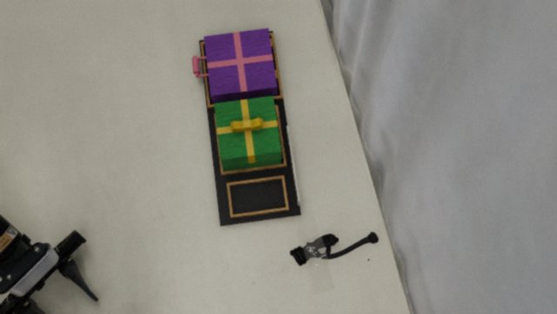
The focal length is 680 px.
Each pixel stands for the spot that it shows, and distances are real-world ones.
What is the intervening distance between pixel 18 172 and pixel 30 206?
5.9 cm

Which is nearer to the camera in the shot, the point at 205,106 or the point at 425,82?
the point at 425,82

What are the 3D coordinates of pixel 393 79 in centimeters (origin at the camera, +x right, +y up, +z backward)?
(13.8, 9.2, -81.5)

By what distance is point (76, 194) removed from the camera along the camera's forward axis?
1041mm

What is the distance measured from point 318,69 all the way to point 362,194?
0.719 feet

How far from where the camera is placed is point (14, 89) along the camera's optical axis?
43.23 inches

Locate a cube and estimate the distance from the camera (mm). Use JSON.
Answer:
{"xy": [257, 133], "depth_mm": 998}

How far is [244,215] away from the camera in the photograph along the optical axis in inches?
40.03

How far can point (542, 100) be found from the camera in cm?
45.6

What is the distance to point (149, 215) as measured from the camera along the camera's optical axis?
3.377ft

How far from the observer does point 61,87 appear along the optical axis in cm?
109.8

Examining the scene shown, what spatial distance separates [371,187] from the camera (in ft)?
3.411

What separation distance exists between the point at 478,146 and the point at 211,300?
530mm

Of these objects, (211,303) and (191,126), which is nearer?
(211,303)

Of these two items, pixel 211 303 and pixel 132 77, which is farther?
pixel 132 77

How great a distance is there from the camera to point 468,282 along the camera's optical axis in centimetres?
68.7

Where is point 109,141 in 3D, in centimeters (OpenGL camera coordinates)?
(-26.5, 2.4, -106.8)

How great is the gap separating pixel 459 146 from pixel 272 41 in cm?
54.2

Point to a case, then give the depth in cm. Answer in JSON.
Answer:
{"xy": [248, 71], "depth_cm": 106.5}
